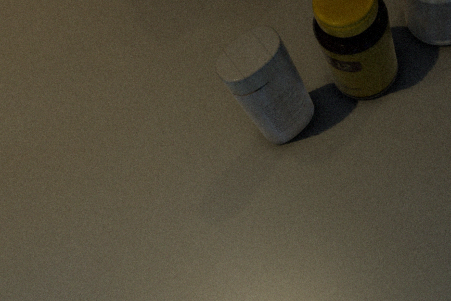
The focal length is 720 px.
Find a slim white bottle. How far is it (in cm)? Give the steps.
Position in the image: (285, 113)
Opposite edges: (251, 120), (304, 85)
Apparent size = √((304 - 251)² + (120 - 85)²) = 64 px
Real size ≈ 4.5 cm
Distance = focal length · real size / apparent size = 720 · 4.5 / 64 = 50.6 cm
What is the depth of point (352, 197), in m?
0.522
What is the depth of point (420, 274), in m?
0.491
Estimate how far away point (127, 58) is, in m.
0.617
